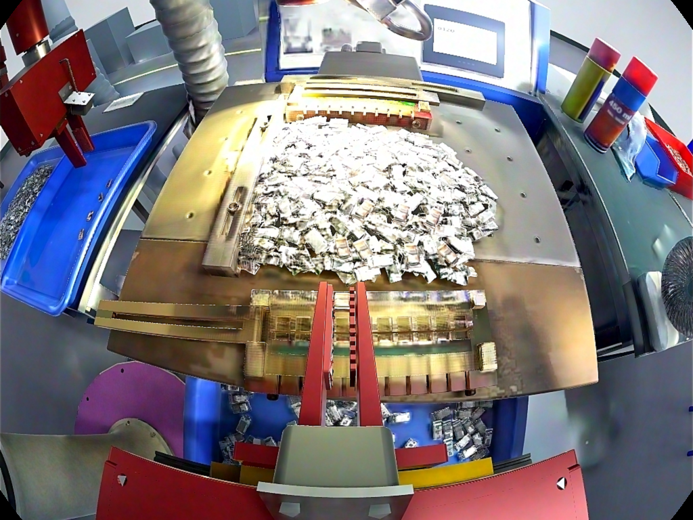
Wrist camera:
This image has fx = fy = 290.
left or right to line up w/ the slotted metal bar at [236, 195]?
The answer is left.
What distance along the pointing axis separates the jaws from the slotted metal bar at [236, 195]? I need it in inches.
Looks like 3.8 in.
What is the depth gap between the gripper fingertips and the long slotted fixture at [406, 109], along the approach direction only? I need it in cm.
20.6 cm along the approach axis.
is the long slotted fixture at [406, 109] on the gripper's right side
Yes.
